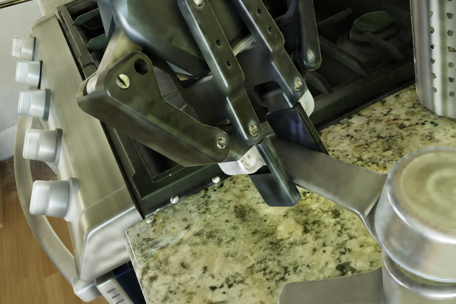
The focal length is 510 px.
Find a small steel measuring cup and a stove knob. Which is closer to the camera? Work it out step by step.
Small steel measuring cup: pixel (422, 228), depth ≈ 19.7 cm
Stove knob: pixel (49, 199), depth ≈ 53.6 cm
Compare the depths: 19.7 < 53.6
Closer to the camera: small steel measuring cup
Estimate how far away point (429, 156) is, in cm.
22.1
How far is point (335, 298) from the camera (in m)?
0.314
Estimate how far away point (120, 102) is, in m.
0.182
